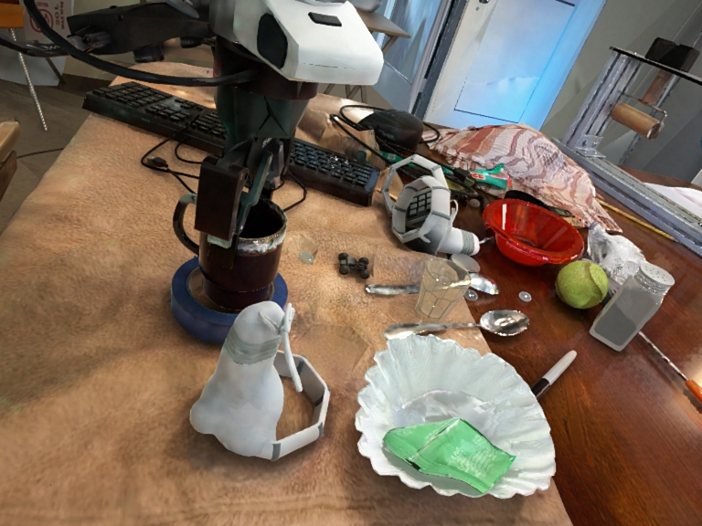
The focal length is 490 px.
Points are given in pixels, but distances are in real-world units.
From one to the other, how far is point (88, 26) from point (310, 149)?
0.515m

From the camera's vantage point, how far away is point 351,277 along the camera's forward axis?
57.4 cm

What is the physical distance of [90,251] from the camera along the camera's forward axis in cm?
46.9

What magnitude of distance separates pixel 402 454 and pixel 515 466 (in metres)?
0.103

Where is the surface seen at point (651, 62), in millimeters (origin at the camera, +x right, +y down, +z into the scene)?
(606, -405, 994)

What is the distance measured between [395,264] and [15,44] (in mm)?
434

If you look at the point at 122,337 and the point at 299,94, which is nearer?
the point at 299,94

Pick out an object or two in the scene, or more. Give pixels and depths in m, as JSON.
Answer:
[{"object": "yellow tennis ball", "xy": [574, 284], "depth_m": 0.637}, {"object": "green sachet", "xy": [461, 439], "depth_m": 0.397}, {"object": "roller", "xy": [628, 113], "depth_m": 1.076}, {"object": "red bowl", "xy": [520, 226], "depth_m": 0.780}, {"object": "black keyboard", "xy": [137, 96], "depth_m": 0.762}, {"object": "light grey gadget", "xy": [249, 411], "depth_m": 0.340}]

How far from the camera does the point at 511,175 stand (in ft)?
3.077

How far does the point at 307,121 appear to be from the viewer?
879mm

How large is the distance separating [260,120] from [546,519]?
0.373 m

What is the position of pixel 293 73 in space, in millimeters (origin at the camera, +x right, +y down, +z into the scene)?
(-32, -105, 272)

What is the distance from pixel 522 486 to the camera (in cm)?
36.0

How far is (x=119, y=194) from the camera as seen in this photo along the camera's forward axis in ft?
1.897

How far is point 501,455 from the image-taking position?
1.302 ft

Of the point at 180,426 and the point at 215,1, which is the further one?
the point at 180,426

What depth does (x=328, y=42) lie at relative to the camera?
27.7 cm

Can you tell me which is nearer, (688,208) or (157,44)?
(157,44)
